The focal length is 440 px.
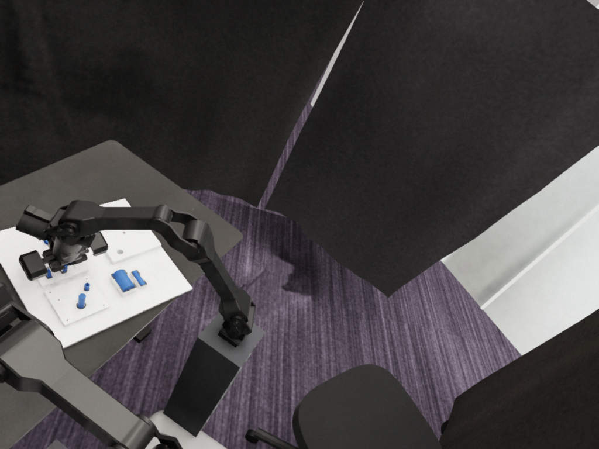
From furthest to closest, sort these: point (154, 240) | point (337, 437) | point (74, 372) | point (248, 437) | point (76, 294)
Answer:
point (248, 437) → point (337, 437) → point (154, 240) → point (76, 294) → point (74, 372)

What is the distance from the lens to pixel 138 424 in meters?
0.56

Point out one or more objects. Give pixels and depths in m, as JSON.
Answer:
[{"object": "large blue cylinder", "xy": [123, 283], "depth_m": 1.159}]

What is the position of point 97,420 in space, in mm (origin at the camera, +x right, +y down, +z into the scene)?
(-249, 242, 545)

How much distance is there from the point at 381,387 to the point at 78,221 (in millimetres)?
1199

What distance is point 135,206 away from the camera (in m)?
1.40

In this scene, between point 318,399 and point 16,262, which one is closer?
point 16,262

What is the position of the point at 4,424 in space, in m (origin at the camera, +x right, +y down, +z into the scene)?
(-0.592, 0.401, 0.887)

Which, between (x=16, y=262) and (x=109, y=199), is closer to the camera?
(x=16, y=262)

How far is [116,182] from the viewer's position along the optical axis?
4.730 ft

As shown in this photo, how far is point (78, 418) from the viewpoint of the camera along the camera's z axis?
55.3 centimetres

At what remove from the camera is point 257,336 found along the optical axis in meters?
1.25

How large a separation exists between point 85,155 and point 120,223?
67.4cm

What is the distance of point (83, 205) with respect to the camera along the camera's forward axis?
0.94 m

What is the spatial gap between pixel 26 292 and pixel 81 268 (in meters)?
0.14

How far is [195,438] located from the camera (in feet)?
4.92

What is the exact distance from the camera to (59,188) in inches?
52.62

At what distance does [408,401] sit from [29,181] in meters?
1.47
